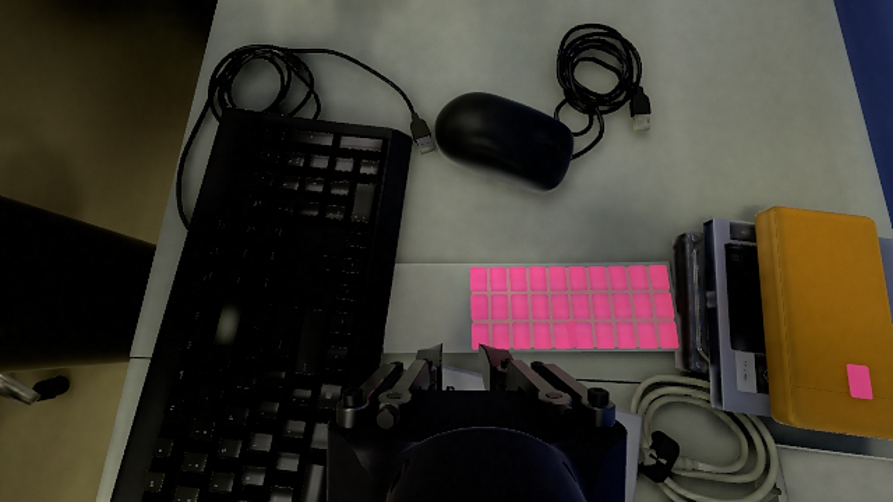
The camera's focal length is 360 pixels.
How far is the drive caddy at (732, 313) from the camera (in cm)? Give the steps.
Physical size ≈ 12.8 cm
Edges: (725, 219), (741, 412)
Size in the image = √((741 − 725)² + (412 − 219)²) = 194 px
Distance = focal length × physical size / size in the image = 360 × 12.8 / 194 = 23.8 cm
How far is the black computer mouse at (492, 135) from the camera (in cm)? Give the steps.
Physical size ≈ 11.1 cm
Edges: (436, 116), (570, 163)
Size in the image = √((570 − 436)² + (163 − 116)²) = 142 px
Distance = focal length × physical size / size in the image = 360 × 11.1 / 142 = 28.1 cm
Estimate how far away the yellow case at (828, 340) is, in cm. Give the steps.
Physical size ≈ 13.8 cm
Edges: (818, 210), (836, 433)
Size in the image = √((836 − 818)² + (433 − 210)²) = 224 px
Distance = focal length × physical size / size in the image = 360 × 13.8 / 224 = 22.2 cm
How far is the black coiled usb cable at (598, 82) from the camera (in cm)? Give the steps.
Physical size ≈ 6.9 cm
Edges: (565, 96), (641, 66)
Size in the image = √((641 − 565)² + (96 − 66)²) = 82 px
Distance = focal length × physical size / size in the image = 360 × 6.9 / 82 = 30.3 cm
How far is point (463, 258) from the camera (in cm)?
27.9
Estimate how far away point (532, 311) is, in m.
0.267
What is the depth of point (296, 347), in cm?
24.4
